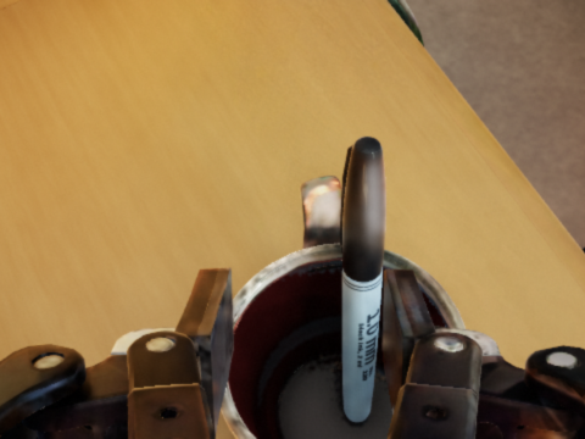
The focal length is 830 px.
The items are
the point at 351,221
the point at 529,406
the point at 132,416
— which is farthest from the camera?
the point at 351,221

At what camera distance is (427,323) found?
0.159m

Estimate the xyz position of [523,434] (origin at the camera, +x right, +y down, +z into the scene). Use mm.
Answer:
(39, 37, 140)

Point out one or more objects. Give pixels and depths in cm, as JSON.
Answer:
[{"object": "marker", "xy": [365, 344], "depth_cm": 26.7}]

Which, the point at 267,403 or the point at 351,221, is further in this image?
the point at 267,403

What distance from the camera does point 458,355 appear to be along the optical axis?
5.56 inches

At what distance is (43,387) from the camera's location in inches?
5.26

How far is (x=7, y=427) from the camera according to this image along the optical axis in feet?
0.420

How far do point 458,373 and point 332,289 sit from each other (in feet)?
0.485

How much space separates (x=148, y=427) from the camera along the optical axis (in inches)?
4.44

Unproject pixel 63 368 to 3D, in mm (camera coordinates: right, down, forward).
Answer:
(-38, 25, 138)

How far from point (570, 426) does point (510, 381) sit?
0.041 ft

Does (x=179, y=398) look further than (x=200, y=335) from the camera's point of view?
No

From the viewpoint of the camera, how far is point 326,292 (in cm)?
28.3

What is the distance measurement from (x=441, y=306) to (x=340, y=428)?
87mm

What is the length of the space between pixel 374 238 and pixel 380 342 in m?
0.087

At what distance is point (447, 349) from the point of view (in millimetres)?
143

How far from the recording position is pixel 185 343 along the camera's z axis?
0.145 m
